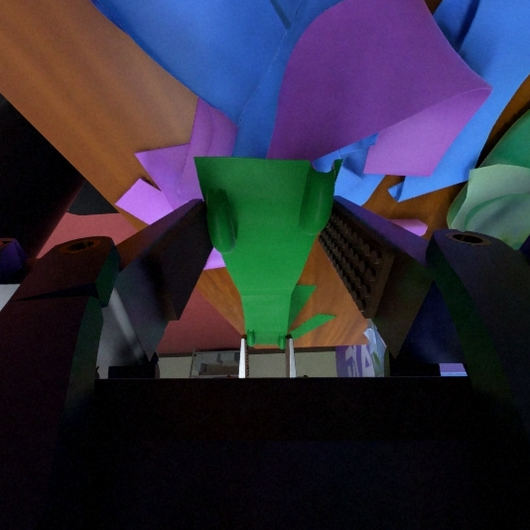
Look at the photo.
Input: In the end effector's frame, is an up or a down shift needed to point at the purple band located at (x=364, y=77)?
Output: It's up.
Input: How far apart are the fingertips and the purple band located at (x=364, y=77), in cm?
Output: It's 7.8cm.
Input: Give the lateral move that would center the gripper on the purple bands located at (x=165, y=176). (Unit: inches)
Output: Approximately 3.5in left.
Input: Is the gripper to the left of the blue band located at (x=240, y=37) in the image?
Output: nope
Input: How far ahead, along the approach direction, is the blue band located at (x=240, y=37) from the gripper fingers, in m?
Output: 0.053m ahead.
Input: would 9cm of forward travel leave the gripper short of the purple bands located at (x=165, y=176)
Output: yep
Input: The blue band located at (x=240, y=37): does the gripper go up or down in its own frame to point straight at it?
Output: It's up in the gripper's frame.
